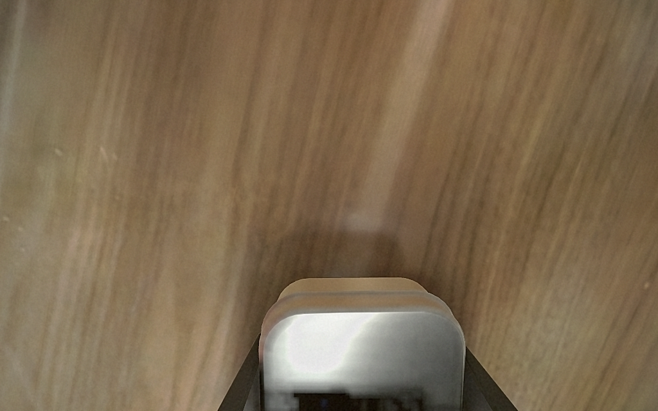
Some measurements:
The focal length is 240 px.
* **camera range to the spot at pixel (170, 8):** 10 centimeters
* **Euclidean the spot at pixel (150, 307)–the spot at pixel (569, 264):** 20 centimeters
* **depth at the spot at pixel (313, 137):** 11 centimeters
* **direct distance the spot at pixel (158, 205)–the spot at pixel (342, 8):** 12 centimeters
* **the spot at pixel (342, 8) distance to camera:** 10 centimeters
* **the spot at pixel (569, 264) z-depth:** 11 centimeters
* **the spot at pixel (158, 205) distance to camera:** 11 centimeters
